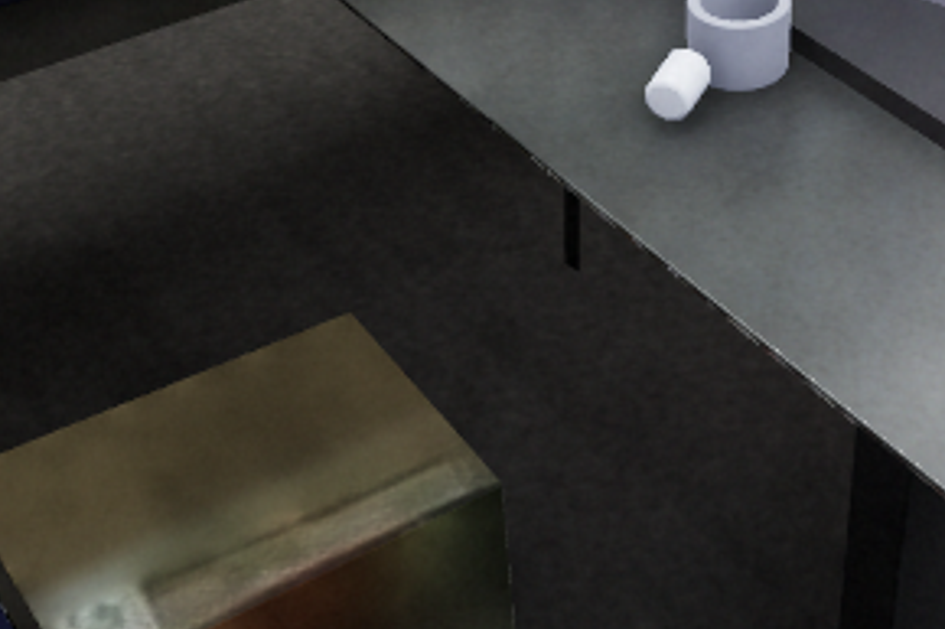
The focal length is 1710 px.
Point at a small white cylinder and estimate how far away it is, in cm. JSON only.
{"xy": [676, 96], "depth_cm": 80.5}
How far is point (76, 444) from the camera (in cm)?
138.1
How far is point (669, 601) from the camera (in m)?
1.50
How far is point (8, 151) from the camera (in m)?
1.99
